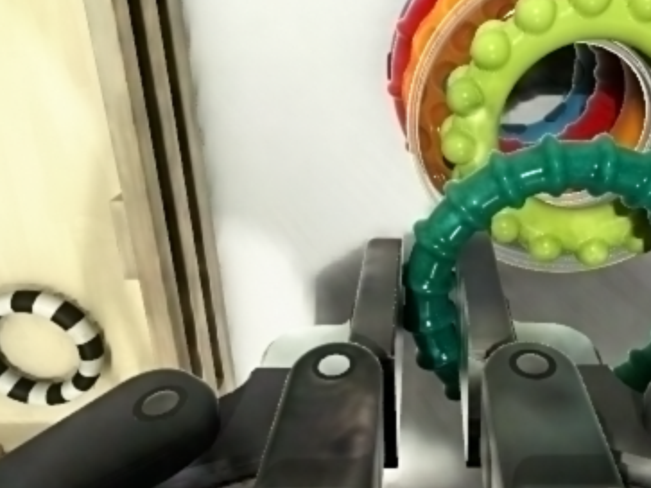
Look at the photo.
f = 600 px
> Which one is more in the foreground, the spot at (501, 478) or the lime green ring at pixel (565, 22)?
The spot at (501, 478) is closest.
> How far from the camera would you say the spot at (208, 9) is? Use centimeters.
It's roughly 23.5 centimeters from the lens.
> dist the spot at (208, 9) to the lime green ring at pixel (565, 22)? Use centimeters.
~15.9 centimeters
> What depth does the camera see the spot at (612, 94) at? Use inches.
I'd estimate 7.0 inches.
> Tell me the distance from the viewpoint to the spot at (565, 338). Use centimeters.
8.5 centimeters, roughly.
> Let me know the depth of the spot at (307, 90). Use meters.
0.243 meters.
